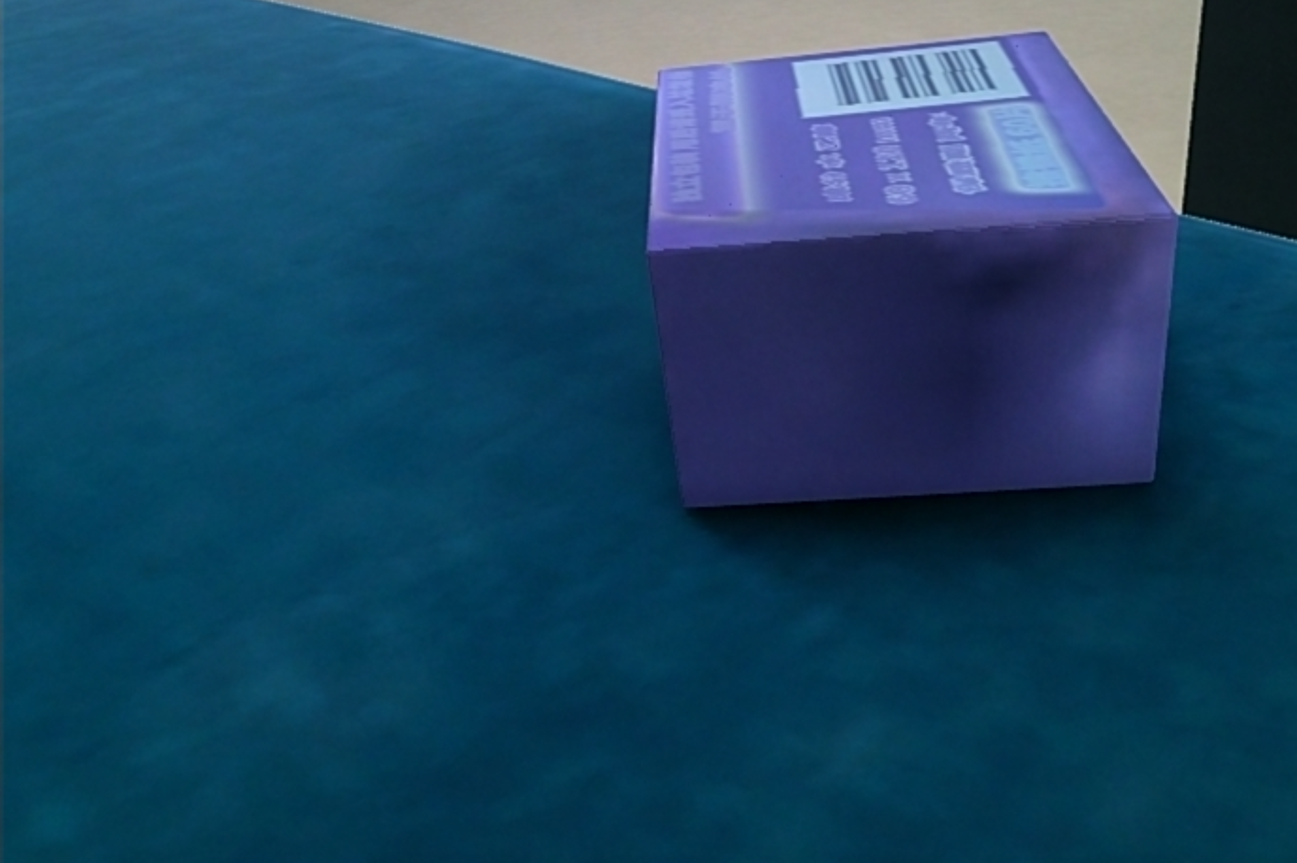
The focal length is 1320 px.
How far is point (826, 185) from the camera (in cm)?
18.2
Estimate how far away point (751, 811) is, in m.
0.15
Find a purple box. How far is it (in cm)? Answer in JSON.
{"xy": [843, 321], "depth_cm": 17.6}
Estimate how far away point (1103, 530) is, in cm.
18.2
